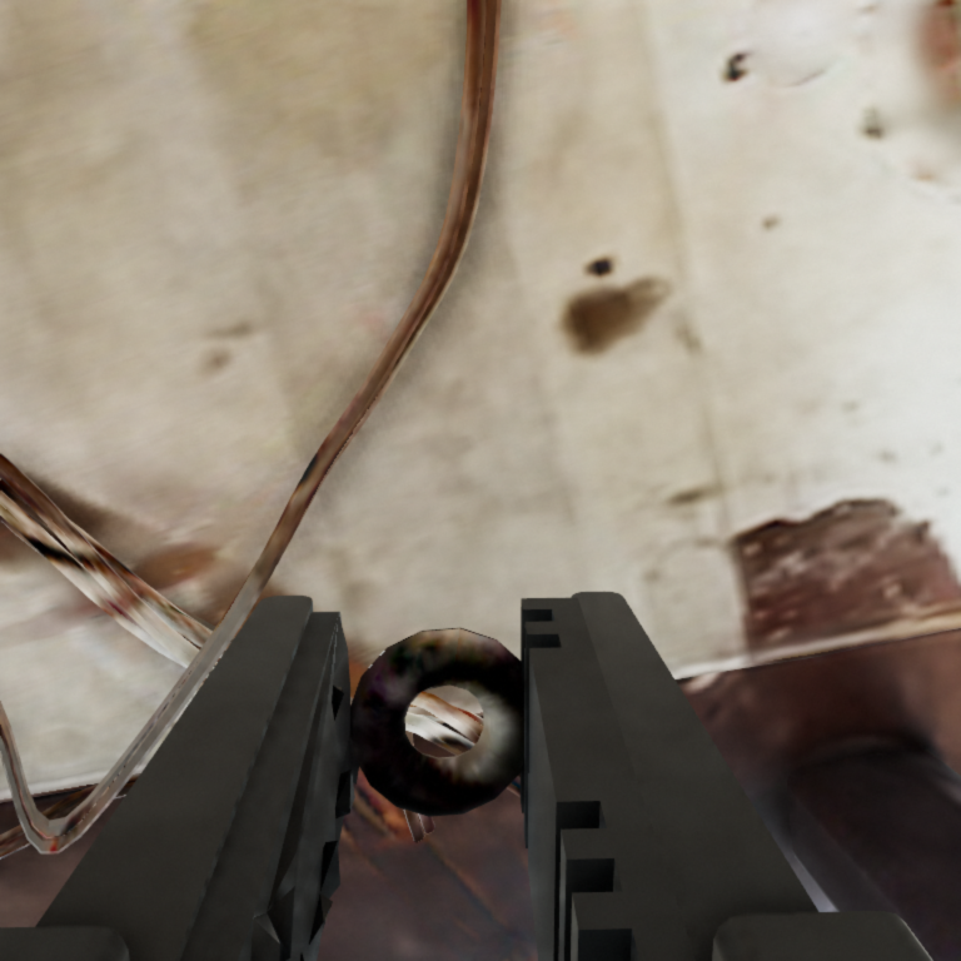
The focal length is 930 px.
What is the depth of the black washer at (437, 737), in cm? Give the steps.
Real span ≈ 1.4 cm
Edges: (437, 629), (437, 815)
Span in the image = 815 - 629 = 186 px
Depth = focal length * real span / span in the image = 930 * 1.4 / 186 = 7.0 cm
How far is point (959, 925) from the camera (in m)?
0.133
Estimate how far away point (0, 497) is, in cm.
15.1
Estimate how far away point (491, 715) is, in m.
0.066
